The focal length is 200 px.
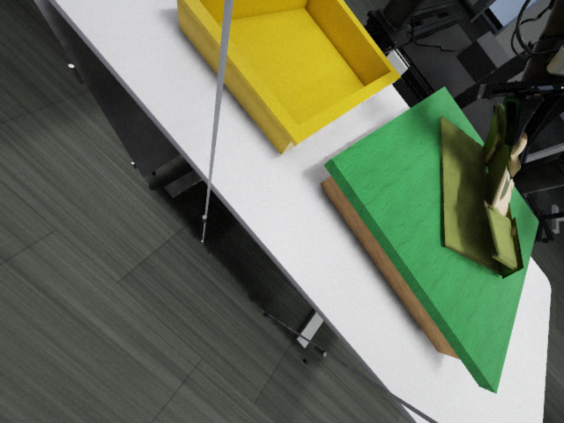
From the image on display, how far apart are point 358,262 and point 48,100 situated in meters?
1.398

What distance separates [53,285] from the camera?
0.721 metres

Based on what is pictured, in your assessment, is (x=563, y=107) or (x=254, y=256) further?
(x=254, y=256)

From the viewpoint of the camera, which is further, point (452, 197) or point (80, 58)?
point (80, 58)

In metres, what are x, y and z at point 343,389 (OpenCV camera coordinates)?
(0.317, 0.919, 1.017)

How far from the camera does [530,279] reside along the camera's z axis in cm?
55.3

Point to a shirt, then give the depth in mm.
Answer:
(475, 212), 374 mm

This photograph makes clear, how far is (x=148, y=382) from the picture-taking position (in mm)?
749

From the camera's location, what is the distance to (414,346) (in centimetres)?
34.4

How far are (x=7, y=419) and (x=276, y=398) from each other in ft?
2.936

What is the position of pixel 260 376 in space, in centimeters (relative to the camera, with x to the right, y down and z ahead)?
(-9.8, 75.0, 89.2)

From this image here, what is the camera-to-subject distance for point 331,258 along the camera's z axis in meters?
0.327

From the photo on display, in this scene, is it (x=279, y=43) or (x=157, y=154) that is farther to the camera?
(x=157, y=154)

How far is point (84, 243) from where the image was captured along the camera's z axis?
784 millimetres

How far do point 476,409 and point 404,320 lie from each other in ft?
0.706

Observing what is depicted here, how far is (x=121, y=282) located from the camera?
796 millimetres

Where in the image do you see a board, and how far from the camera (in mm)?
(397,233), 292 mm

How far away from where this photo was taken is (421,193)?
34.1 cm

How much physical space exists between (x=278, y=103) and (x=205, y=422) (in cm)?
115.0
